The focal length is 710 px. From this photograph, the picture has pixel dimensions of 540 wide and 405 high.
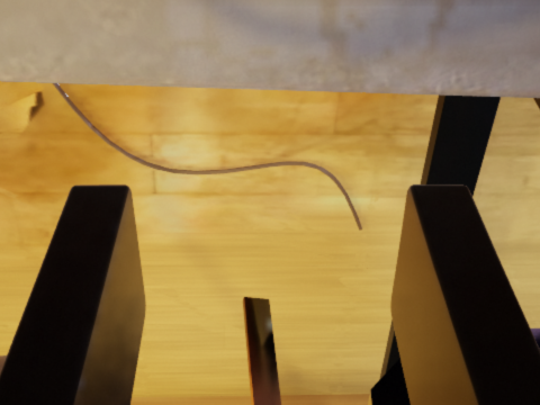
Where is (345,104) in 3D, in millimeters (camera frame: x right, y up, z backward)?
(122, 159, -1156)

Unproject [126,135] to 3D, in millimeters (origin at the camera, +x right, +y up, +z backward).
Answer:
(-237, 111, -1175)

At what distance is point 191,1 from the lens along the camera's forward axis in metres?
0.19

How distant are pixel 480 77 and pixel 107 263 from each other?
169 mm

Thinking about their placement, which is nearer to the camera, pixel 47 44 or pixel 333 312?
pixel 47 44

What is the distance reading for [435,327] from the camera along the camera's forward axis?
0.07 meters

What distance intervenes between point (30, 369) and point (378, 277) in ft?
4.70

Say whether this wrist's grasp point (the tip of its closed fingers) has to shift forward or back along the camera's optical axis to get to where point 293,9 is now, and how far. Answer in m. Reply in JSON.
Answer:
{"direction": "forward", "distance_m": 0.102}

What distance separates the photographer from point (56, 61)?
204 mm

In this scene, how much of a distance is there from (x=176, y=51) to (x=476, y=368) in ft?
0.52

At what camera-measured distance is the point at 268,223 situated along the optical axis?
133.9 centimetres

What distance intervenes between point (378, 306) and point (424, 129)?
0.48m

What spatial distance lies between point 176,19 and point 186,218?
113.2cm

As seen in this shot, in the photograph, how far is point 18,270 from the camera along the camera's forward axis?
139.3 centimetres

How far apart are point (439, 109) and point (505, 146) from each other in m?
0.26

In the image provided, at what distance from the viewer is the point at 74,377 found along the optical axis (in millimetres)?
61

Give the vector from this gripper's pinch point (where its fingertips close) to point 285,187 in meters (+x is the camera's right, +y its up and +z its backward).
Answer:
(0.027, 0.033, -1.182)

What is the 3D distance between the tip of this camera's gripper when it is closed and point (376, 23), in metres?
0.12

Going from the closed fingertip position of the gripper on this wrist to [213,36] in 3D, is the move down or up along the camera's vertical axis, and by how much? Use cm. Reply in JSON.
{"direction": "up", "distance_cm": 5.2}

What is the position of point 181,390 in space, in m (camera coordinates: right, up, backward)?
(-0.214, -0.457, -1.728)

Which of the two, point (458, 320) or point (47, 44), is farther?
point (47, 44)

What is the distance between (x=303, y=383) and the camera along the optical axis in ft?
5.68

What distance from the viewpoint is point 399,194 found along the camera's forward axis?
4.279 ft

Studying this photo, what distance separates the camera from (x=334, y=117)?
1174 mm

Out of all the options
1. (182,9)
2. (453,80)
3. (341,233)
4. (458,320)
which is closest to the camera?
(458,320)

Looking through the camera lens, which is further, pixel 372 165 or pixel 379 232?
pixel 379 232

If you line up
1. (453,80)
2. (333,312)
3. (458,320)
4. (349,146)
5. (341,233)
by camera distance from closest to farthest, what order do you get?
(458,320) → (453,80) → (349,146) → (341,233) → (333,312)
